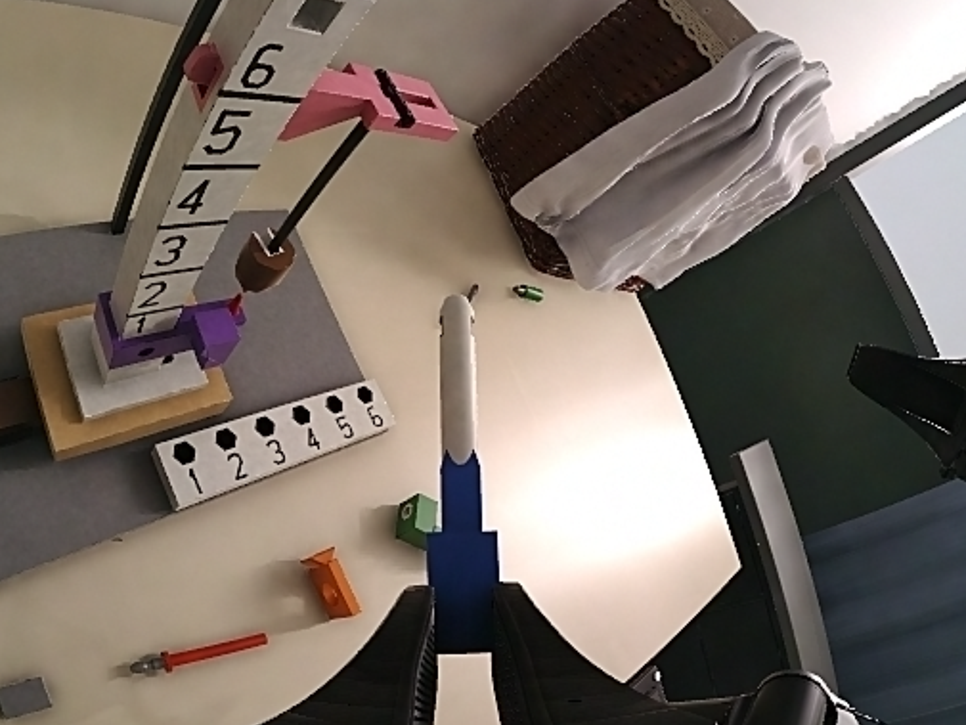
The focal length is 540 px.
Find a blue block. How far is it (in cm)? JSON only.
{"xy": [475, 572], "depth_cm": 11.6}
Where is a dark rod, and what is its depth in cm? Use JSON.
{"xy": [324, 176], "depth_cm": 18.6}
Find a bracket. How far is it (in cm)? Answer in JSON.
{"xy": [333, 90], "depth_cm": 13.8}
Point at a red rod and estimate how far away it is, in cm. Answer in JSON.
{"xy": [211, 651], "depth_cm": 23.8}
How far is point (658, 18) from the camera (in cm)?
44.2
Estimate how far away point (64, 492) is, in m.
0.22
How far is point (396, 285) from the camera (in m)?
0.45
